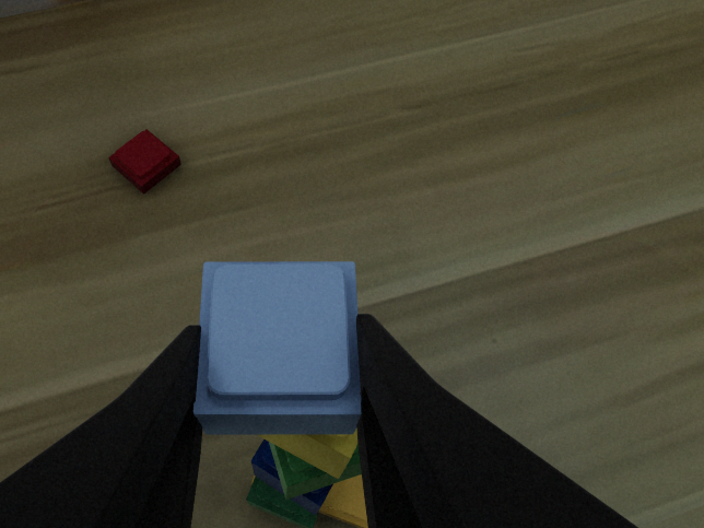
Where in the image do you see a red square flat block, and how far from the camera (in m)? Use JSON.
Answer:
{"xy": [139, 163], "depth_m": 0.371}

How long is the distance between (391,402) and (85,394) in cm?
27.8

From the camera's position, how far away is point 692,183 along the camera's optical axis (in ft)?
1.388

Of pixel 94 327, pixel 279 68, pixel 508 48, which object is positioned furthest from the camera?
pixel 508 48

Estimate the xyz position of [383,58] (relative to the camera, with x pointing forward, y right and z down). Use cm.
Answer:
(44.8, 2.2, -14.8)

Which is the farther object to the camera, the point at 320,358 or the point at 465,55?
the point at 465,55

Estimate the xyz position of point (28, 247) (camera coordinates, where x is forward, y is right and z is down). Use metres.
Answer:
(0.354, -0.193, -0.010)

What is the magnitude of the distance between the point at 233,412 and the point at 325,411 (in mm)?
17

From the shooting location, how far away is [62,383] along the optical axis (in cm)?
32.1

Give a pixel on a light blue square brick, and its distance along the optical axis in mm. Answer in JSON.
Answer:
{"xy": [295, 335], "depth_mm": 118}

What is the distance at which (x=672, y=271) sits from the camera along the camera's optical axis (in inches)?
15.42

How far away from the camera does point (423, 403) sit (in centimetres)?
8.6

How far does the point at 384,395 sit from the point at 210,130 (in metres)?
0.343

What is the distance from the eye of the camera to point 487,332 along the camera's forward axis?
361mm

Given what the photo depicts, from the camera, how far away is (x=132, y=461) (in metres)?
0.074

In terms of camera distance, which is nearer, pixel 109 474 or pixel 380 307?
pixel 109 474

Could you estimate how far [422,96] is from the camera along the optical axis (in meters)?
0.435

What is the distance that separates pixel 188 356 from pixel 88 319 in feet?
0.860

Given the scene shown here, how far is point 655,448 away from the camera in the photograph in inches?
13.47
